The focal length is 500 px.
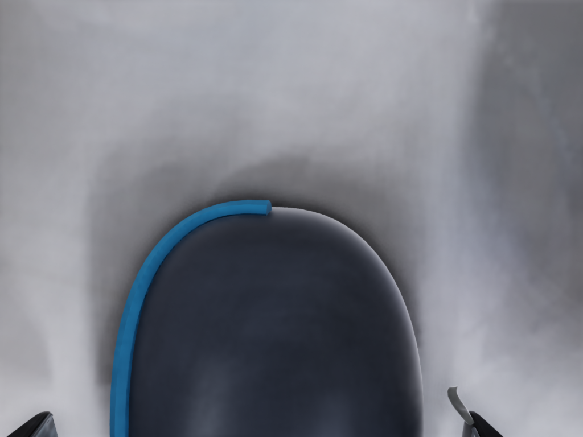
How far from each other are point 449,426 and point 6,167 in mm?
116

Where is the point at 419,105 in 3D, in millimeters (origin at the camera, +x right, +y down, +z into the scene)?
(27, -24, 106)

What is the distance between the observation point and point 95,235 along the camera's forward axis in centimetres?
10.8

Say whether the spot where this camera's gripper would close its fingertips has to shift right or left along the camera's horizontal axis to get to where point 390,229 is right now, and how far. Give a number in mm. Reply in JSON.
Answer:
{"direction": "right", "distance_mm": 29}

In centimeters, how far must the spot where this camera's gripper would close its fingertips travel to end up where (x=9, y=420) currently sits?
5.9

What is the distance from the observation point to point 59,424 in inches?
4.53

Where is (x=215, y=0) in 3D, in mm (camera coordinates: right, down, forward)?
(-15, -44, 101)

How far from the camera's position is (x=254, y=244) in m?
0.083

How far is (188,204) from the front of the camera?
10.8cm

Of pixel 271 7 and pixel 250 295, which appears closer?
pixel 250 295

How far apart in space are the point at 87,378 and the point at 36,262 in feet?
0.095

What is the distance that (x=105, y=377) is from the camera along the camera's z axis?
114 millimetres

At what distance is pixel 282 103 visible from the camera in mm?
105

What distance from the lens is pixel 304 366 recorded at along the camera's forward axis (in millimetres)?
78

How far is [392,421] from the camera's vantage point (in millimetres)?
83

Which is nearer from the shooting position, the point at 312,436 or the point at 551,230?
the point at 312,436

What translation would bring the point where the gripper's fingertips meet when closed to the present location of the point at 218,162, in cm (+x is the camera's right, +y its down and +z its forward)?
(-0.9, -5.7, 0.6)

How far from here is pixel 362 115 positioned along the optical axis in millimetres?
106

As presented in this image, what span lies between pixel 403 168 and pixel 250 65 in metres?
0.039

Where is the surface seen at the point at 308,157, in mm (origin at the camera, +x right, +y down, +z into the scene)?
(4, -13, 107)

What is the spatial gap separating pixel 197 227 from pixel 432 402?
7.1cm

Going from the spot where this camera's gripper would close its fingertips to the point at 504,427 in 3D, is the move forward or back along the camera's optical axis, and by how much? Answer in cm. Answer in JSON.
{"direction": "forward", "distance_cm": 1.9}

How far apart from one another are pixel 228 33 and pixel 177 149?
26 mm
